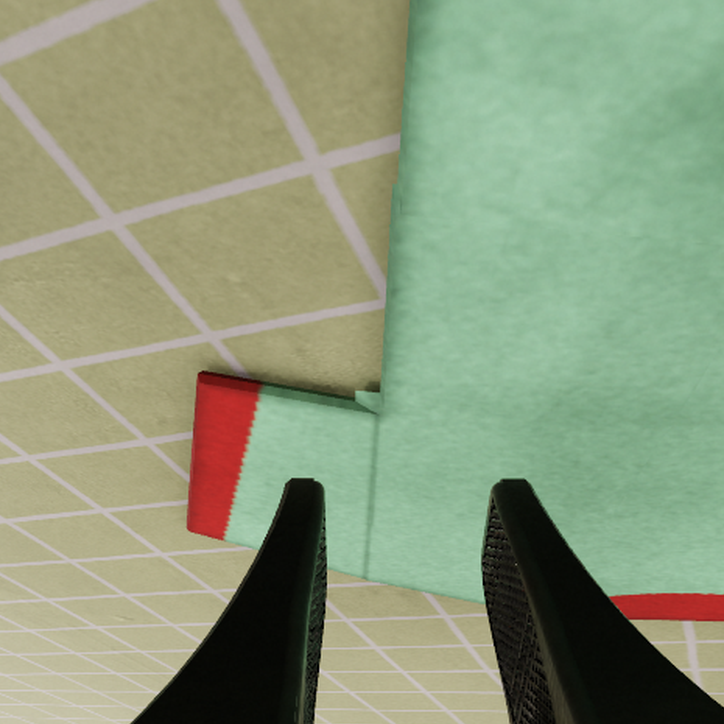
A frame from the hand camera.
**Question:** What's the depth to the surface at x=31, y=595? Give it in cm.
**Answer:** about 37.6 cm

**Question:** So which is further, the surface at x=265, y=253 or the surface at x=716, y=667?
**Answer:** the surface at x=716, y=667

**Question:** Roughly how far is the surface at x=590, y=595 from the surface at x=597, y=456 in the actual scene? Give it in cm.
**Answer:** about 10.9 cm

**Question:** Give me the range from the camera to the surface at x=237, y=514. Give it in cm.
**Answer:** about 26.9 cm

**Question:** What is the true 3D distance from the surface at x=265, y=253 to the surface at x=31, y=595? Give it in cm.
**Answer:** about 27.7 cm

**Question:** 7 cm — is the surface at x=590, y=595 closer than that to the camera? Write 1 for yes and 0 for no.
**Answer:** 0

